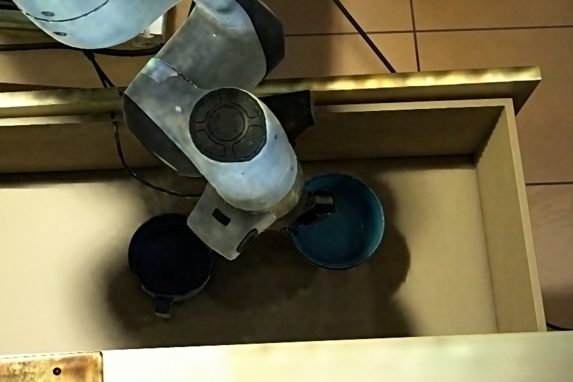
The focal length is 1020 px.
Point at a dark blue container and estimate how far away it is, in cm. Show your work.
Pixel: (151, 259)
Edge pixels: (141, 224), (194, 294)
Size in pixels = √((194 − 141)² + (294 − 224)²) = 88 px
Actual size ≈ 11.0 cm
Distance from the camera = focal length × actual size / size in pixels = 1020 × 11.0 / 88 = 127.5 cm
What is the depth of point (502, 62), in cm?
217.9
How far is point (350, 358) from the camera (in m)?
1.041
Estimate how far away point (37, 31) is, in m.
1.299
